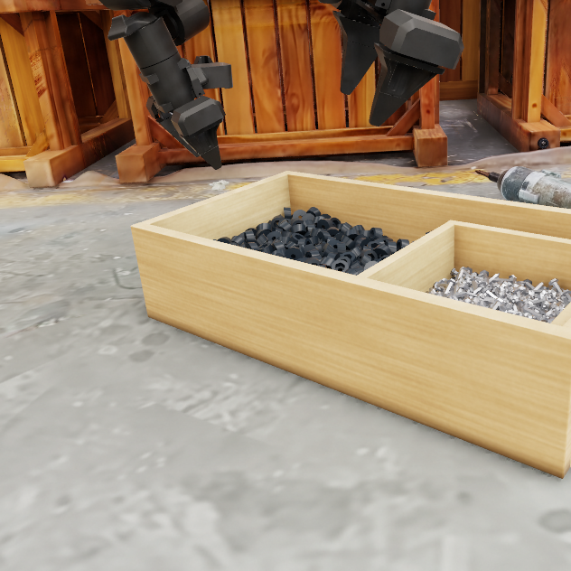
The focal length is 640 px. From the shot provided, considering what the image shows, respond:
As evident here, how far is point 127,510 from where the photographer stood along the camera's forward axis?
0.35 metres

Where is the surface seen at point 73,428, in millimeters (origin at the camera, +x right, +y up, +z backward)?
(-137, -93, -430)

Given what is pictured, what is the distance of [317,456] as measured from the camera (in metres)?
0.38

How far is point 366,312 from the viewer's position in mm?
390

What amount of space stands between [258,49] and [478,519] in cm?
86.4

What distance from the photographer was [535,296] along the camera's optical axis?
43.4cm

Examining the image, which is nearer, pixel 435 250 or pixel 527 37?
pixel 435 250

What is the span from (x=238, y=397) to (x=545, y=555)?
0.22 metres

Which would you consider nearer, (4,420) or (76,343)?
(4,420)

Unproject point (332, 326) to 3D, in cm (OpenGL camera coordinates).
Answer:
(3.1, -2.6, -41.6)

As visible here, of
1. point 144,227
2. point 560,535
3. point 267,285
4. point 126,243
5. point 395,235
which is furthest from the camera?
point 126,243

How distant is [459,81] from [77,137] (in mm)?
878

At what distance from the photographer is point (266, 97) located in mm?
1046

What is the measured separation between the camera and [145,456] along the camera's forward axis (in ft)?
1.30

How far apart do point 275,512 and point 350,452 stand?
0.06 metres

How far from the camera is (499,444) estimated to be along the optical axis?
358 mm

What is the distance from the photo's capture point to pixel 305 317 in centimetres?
43.0

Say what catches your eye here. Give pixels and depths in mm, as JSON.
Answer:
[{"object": "light wooden parts box", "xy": [531, 397], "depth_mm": 332}]
